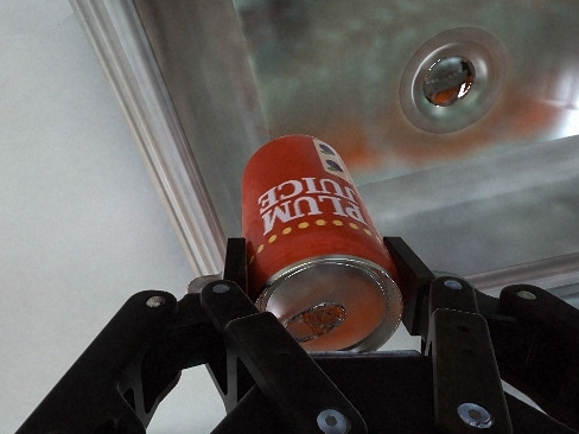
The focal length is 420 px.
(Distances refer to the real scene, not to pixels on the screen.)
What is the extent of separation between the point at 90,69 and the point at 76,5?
34 millimetres

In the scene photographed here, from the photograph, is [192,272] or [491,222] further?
[491,222]

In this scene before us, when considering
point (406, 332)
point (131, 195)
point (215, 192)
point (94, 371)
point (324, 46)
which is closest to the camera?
point (94, 371)

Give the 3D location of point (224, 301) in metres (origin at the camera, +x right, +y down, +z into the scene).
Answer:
(-0.018, 0.023, 0.114)

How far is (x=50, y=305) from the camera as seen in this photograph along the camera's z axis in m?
0.328

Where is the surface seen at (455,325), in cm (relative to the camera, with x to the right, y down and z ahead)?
(3.9, 2.5, 10.2)

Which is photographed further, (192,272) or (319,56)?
(319,56)

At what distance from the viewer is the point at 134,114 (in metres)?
0.246

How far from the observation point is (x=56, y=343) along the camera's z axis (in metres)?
0.352

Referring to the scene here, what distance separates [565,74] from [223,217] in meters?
0.318

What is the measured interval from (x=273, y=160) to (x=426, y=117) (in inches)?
9.68

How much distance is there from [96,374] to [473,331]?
3.33 inches

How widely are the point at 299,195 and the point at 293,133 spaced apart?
0.761 ft

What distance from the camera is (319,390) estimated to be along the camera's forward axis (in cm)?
7.9

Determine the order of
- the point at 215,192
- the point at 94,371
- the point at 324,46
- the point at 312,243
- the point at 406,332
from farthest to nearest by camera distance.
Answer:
the point at 406,332 → the point at 324,46 → the point at 215,192 → the point at 312,243 → the point at 94,371

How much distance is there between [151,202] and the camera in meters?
0.283

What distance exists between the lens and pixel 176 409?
0.415 metres

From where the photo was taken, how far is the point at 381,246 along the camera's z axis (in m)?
0.148

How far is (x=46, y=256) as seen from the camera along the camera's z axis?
30.1cm

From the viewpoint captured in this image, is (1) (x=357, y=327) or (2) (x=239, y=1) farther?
(2) (x=239, y=1)

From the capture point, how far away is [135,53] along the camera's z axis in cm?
22.9

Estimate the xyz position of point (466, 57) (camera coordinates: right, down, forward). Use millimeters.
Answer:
(152, -138, 369)

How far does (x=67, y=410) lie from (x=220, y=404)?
37.1 centimetres
